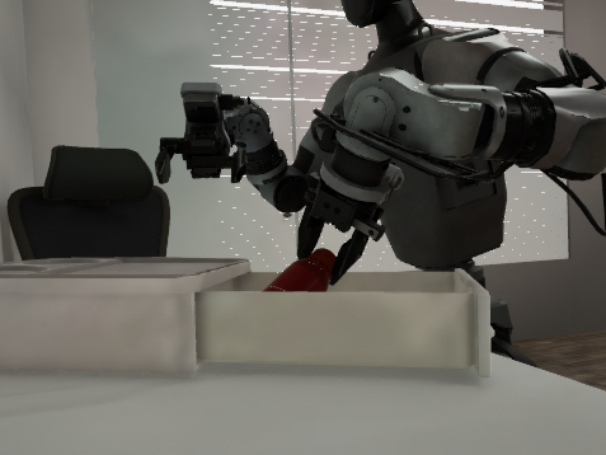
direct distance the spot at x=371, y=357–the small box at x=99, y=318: 22.7 centimeters.
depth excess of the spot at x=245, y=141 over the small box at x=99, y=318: 34.5 centimeters.
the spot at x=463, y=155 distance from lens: 43.3 centimeters.
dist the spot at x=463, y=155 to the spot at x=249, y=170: 47.1 centimeters.
